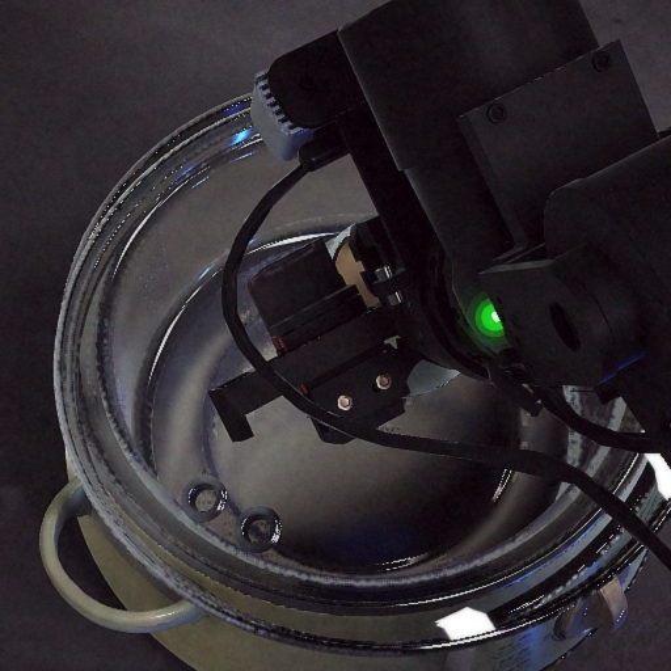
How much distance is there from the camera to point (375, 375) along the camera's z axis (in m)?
0.677

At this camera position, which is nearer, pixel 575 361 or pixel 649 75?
pixel 575 361

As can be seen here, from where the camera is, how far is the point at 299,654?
2.765ft

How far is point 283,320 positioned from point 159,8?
450mm

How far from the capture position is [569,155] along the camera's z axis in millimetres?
552

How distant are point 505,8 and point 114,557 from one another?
38.5 cm

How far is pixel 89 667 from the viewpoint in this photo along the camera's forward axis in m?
0.937

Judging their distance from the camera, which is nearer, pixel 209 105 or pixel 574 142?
pixel 574 142

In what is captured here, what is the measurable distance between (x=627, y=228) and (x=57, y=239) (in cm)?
57.6

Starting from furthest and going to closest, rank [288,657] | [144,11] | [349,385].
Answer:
1. [144,11]
2. [288,657]
3. [349,385]

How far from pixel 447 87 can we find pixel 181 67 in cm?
53.6

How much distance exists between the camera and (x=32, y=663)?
3.075 feet

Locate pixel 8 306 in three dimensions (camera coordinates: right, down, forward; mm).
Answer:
(-150, -14, 1018)

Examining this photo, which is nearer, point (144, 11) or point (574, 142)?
point (574, 142)

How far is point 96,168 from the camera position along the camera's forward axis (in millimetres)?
1053

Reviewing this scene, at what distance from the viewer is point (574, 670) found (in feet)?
3.078

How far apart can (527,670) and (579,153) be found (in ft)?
1.200

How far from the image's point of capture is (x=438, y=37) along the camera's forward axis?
556mm

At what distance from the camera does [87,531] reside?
2.971ft

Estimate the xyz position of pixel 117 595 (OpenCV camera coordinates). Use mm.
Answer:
(-90, 107, 910)

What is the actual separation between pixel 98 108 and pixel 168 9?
2.61 inches

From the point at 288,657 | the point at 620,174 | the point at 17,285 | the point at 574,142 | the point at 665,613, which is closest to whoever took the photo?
the point at 620,174

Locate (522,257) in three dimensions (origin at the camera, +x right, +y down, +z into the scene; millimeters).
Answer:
(46, -19, 544)
